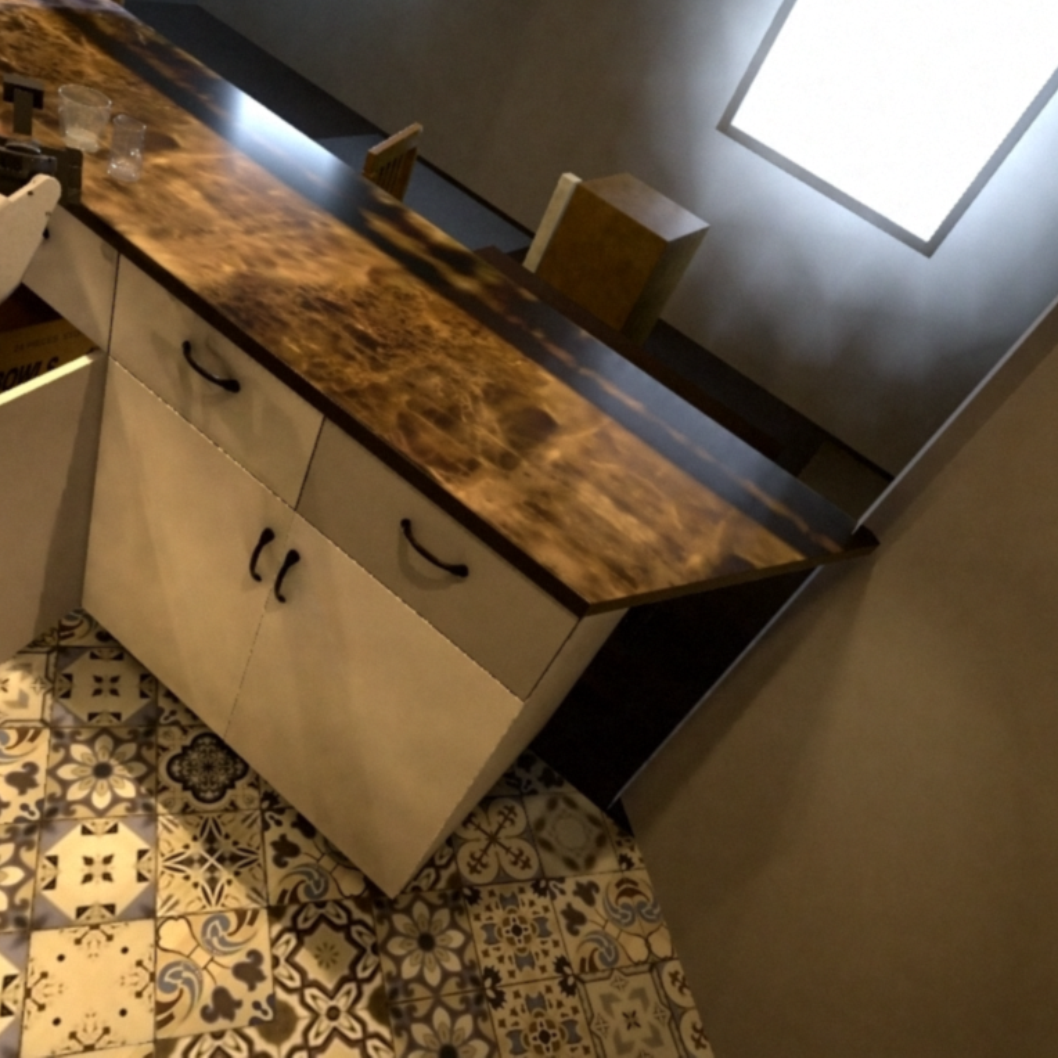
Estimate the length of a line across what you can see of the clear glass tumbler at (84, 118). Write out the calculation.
Actual size ≈ 10.6 cm
Edges: (84, 87), (84, 150)
Apparent size = 150 − 87 = 63 px
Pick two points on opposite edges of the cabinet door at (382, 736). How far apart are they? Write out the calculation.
Actual size ≈ 47.1 cm
Edges: (257, 634), (460, 800)
Apparent size = √((460 − 257)² + (800 − 634)²) = 262 px
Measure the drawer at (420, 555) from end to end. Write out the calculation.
Actual size ≈ 47.2 cm
Edges: (308, 467), (553, 661)
Apparent size = √((553 − 308)² + (661 − 467)²) = 313 px
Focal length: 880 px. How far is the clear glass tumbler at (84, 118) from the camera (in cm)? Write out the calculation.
Distance = focal length × actual size / apparent size = 880 × 10.6 / 63 = 148.1 cm
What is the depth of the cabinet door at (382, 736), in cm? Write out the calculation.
Distance = focal length × actual size / apparent size = 880 × 47.1 / 262 = 158.2 cm
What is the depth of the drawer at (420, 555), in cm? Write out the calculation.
Distance = focal length × actual size / apparent size = 880 × 47.2 / 313 = 132.7 cm
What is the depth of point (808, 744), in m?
1.656
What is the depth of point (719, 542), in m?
1.360
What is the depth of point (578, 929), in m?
1.894
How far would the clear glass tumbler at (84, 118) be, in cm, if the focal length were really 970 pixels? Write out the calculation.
Distance = focal length × actual size / apparent size = 970 × 10.6 / 63 = 163.2 cm
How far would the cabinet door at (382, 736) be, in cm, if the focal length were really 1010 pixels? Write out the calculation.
Distance = focal length × actual size / apparent size = 1010 × 47.1 / 262 = 181.6 cm
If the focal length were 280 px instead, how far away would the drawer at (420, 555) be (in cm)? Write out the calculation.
Distance = focal length × actual size / apparent size = 280 × 47.2 / 313 = 42.2 cm
